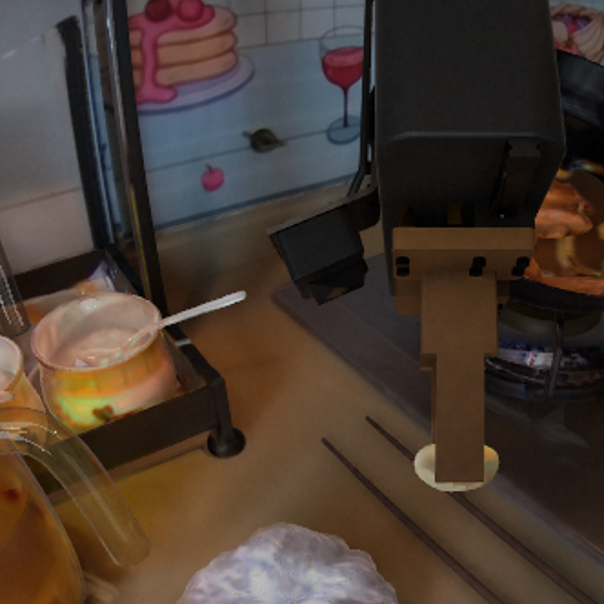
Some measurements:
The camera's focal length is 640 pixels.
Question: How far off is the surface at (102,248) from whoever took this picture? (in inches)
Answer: 21.1 in.

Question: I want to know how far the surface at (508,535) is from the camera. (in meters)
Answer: 0.335 m.

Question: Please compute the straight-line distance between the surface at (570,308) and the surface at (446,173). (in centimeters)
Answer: 29.0 cm.

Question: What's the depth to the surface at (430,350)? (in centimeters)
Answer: 17.4 cm.

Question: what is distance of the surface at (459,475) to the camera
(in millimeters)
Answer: 167 mm.

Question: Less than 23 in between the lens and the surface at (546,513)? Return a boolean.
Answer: True

